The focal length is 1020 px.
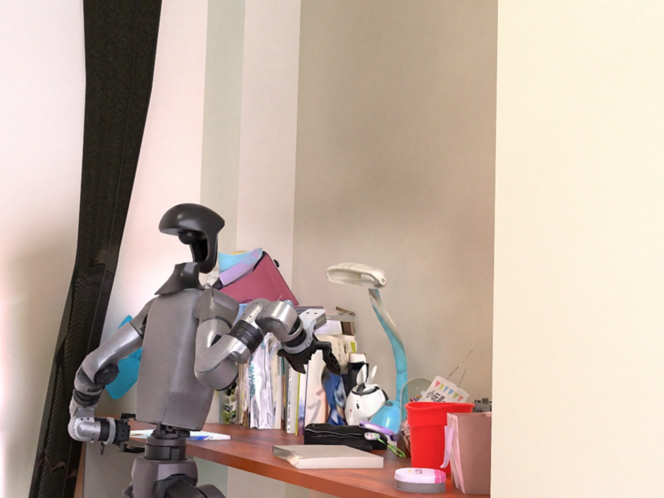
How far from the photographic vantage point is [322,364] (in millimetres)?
2645

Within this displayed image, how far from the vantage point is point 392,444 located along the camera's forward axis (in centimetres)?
243.5

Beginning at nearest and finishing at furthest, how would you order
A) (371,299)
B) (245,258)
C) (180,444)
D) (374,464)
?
(374,464)
(180,444)
(371,299)
(245,258)

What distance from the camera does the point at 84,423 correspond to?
2.369 m

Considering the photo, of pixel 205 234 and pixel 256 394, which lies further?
pixel 256 394

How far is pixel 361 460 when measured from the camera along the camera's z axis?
200.5 centimetres

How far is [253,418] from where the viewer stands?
9.095 feet

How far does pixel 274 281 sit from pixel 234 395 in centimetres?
35.8

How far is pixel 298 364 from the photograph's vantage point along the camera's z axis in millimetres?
2102

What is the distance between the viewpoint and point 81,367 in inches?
91.52

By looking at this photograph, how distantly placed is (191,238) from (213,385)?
41.0cm

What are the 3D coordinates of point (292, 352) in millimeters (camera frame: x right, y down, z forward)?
(-77, 202, 2009)

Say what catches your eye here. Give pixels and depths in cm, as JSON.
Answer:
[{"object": "grey rectangular slab", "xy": [328, 460], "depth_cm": 198.3}]

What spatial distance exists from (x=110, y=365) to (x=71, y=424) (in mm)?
200

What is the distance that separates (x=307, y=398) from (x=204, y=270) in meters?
0.547

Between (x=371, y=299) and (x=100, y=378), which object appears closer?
(x=100, y=378)

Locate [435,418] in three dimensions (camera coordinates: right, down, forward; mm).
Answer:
(195, 320, 1939)

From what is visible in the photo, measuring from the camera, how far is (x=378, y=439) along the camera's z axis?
2301 mm
